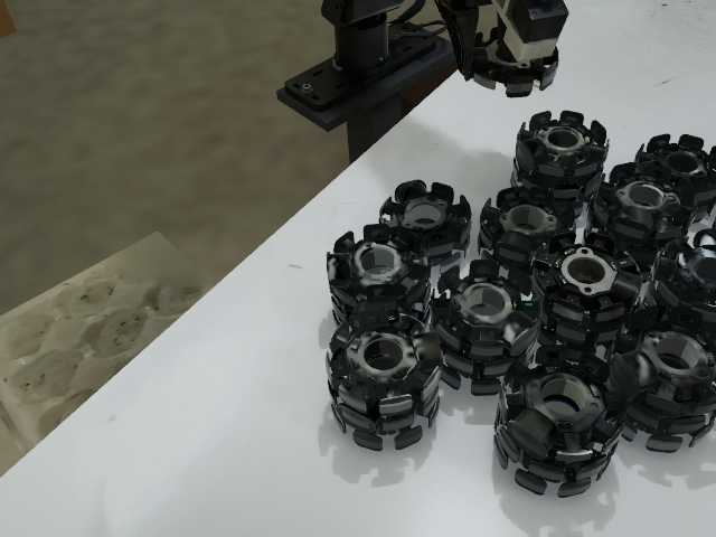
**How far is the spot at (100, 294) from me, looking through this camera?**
129.1cm.

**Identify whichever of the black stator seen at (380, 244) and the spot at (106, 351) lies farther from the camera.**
The spot at (106, 351).

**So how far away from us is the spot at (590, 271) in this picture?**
59.3cm.

